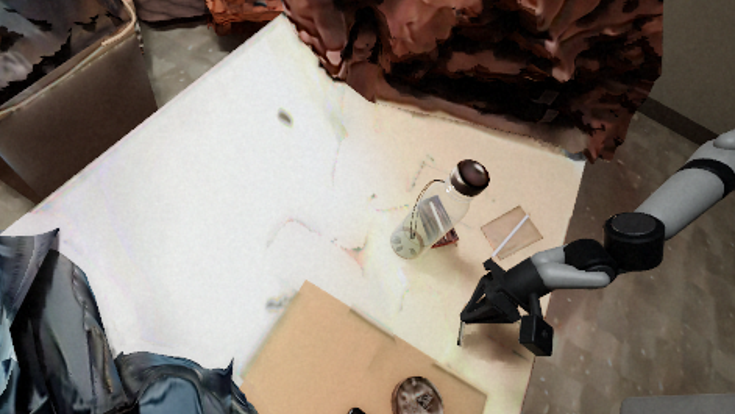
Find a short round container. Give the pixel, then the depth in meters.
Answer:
(415, 392), 0.609 meters

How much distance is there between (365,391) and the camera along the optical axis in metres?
0.61

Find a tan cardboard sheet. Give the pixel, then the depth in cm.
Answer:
(330,364), 61.5 cm

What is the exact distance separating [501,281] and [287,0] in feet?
2.99

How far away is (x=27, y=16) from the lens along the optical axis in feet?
3.84

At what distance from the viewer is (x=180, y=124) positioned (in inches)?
29.72

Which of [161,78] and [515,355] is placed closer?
[515,355]

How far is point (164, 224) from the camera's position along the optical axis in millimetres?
645

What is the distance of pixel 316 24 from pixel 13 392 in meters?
0.93

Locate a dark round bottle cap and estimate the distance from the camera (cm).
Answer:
(473, 183), 54.6 cm

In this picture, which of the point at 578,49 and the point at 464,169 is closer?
the point at 464,169

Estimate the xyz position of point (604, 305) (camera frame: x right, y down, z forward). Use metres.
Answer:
(1.191, 0.506, 2.011)

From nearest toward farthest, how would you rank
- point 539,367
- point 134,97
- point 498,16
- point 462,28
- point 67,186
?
point 67,186
point 498,16
point 462,28
point 134,97
point 539,367

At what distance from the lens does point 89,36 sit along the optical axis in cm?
130.7

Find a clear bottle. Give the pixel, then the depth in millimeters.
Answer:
(420, 222), 642 millimeters

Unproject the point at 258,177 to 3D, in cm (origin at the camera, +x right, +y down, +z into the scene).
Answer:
(-23.1, -6.1, 74.9)

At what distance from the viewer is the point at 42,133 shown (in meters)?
1.10

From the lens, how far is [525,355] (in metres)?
0.73

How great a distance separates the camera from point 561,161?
3.401 feet

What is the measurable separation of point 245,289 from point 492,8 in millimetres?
744

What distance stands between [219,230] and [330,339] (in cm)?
28.6
